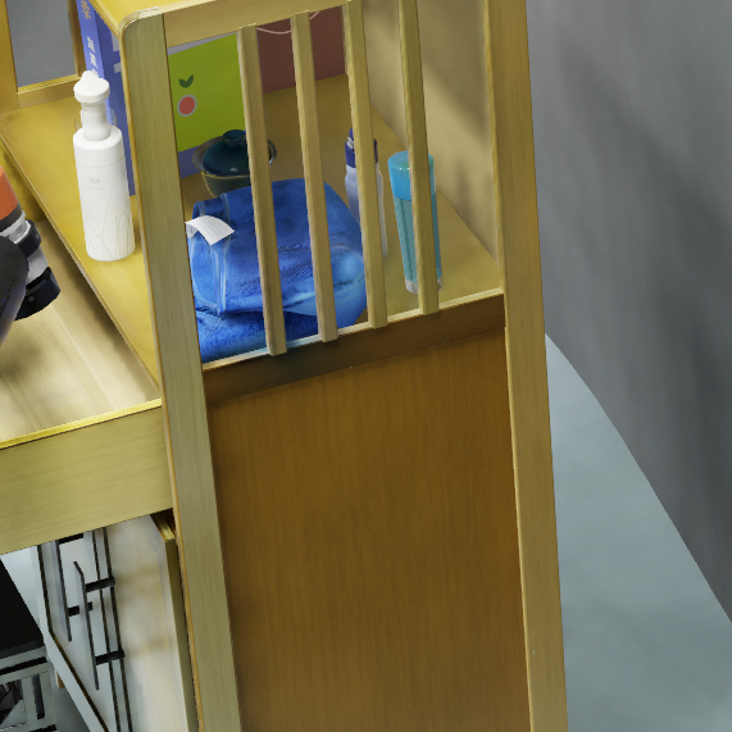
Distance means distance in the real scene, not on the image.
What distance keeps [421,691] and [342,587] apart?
16.4cm

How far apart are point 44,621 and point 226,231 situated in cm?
81.6

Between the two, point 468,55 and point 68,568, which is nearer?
point 468,55

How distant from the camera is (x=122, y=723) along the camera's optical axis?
471.1cm

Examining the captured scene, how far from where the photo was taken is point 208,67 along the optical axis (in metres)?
4.46

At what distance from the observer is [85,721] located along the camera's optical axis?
488.0cm

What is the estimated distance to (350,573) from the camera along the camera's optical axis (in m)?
4.36

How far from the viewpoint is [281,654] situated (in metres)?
4.38

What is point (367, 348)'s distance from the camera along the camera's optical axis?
4.23 metres

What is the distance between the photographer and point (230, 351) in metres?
4.21

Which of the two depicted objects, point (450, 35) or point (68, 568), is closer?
point (450, 35)

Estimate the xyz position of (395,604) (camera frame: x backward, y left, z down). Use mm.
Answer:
(-4401, -28, 229)

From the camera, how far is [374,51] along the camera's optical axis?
4538 mm

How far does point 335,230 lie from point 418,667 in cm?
46.3

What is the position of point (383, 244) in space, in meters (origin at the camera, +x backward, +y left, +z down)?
(-4.344, -0.017, -0.115)

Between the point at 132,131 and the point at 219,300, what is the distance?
0.783 feet
